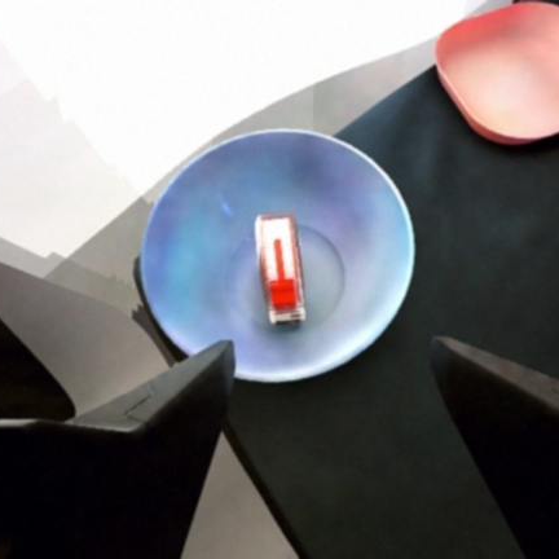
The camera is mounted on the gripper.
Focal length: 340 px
How big is the gap between the gripper tips and the spot at pixel column 322, row 522 in centimeters? Roughly is fine. Digits only. -> 15
Which direction along each gripper axis, and how far, to get the fingertips on the tape measure near column 278, row 233 in centimeters? Roughly is fine. -> left 2 / up 2 / forward 9
Across and up/down, how far is the spot at pixel column 509, row 214 from where the TCP is pointing in centimeters? Roughly is fine. -> right 15 / up 3
How far off is the spot at pixel column 421, row 445 from the fingertips in each gripper direction in centimeters? Roughly is fine. -> right 7 / down 11 / forward 8
Find the distance between the spot at pixel column 509, row 214 and the camera. I need it in centimeters. Roughly is fine. Digits only. -> 26
